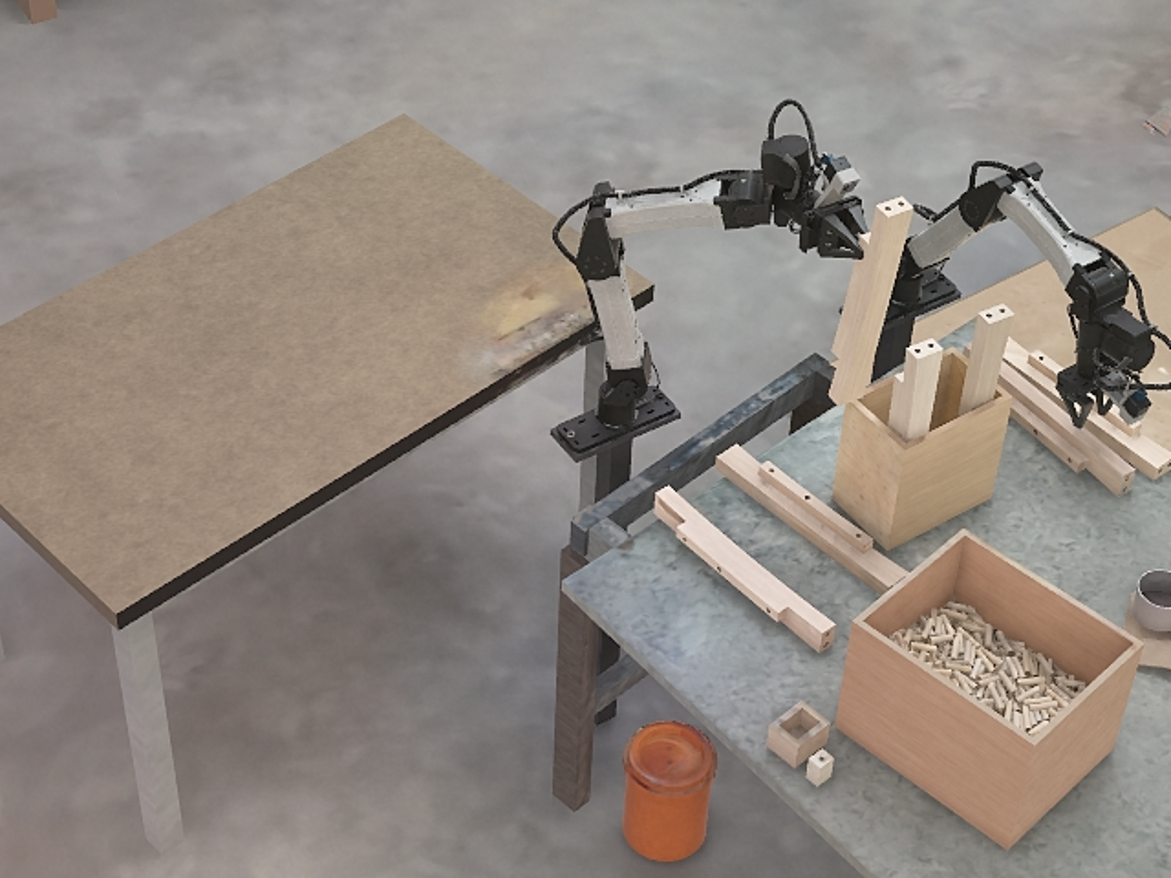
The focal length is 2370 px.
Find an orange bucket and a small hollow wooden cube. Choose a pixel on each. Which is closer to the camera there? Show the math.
Orange bucket: at (672, 820), depth ≈ 416.6 cm
Small hollow wooden cube: at (794, 727), depth ≈ 348.6 cm
Comparison: 348.6 < 416.6
Answer: small hollow wooden cube
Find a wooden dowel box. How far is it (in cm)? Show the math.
Position in the image: (913, 714)
Edge pixels: (874, 603), (1097, 762)
Size in the image = √((1097 − 874)² + (762 − 603)²) = 274 px
Actual size ≈ 40.6 cm
Distance from the camera = focal length × actual size ÷ size in the image = 2370 × 40.6 ÷ 274 = 351.2 cm
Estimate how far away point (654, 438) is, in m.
5.041
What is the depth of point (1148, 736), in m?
3.488
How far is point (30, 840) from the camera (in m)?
4.295
